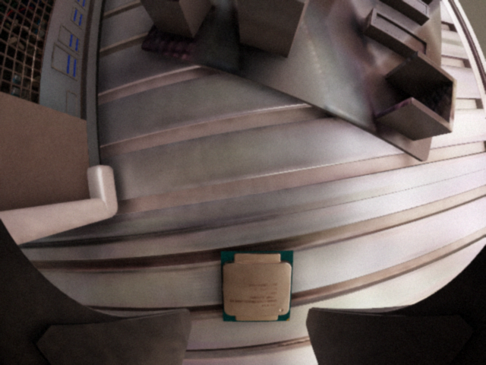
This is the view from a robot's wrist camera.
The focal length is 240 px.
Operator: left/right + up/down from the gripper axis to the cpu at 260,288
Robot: Right: 8 millimeters, down: 12 millimeters.
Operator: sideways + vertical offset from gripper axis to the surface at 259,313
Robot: Right: 8 millimeters, down: 30 millimeters.
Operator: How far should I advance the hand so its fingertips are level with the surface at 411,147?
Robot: ~58 millimeters.
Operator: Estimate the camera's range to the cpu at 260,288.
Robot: ~142 millimeters.
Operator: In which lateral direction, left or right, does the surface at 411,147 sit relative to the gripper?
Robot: Right.
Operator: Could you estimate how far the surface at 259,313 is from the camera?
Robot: ~142 millimeters.
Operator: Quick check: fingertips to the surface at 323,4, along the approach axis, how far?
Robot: ~86 millimeters.
